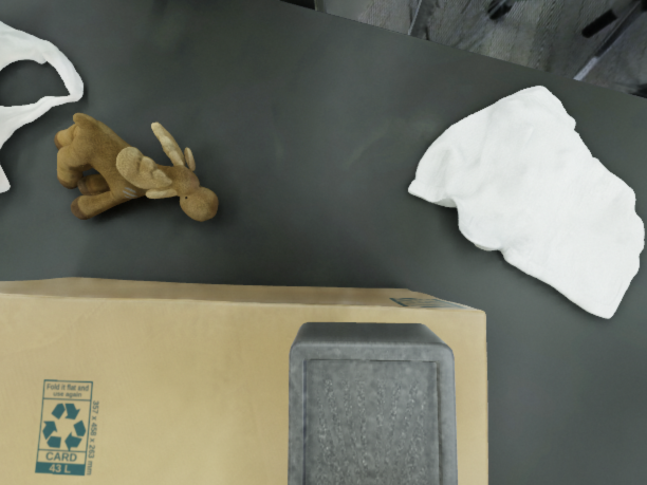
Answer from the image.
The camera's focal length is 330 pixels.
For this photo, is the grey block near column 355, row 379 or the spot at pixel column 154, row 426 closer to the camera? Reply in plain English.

That would be the grey block near column 355, row 379.

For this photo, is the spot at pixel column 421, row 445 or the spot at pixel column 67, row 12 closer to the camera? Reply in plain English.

That would be the spot at pixel column 421, row 445.

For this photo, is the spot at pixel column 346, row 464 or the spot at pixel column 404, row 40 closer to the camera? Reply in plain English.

That would be the spot at pixel column 346, row 464.

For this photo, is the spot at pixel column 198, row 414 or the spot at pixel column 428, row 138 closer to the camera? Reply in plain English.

That would be the spot at pixel column 198, row 414.

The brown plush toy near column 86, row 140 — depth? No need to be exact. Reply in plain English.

About 41 cm.

